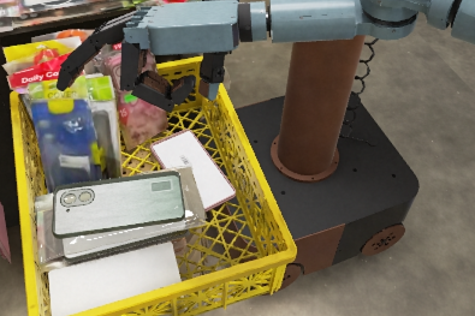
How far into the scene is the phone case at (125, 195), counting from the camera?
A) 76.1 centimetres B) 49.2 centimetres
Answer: A)
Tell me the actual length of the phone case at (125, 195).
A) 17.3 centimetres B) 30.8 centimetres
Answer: A)
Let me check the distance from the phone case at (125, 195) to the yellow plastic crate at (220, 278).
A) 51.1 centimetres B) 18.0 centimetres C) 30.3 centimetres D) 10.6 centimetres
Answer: B)
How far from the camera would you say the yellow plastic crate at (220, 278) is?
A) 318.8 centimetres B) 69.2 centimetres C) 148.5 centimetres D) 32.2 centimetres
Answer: B)
